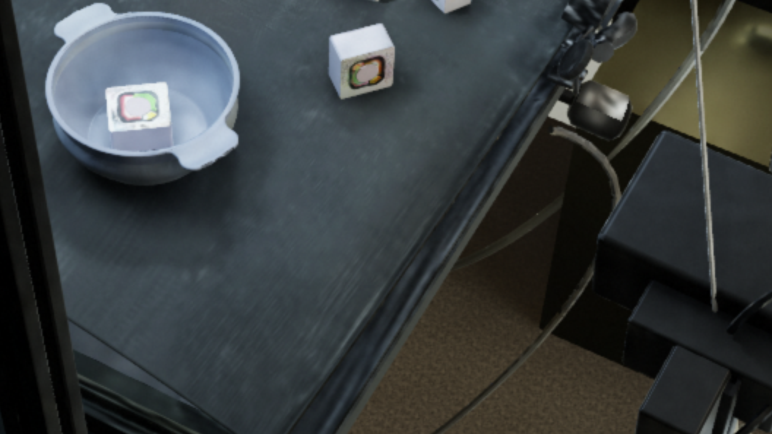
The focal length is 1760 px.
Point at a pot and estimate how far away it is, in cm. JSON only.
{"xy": [215, 76], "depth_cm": 113.6}
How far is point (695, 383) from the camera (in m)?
0.574
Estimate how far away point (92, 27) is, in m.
1.116
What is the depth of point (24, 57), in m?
1.168
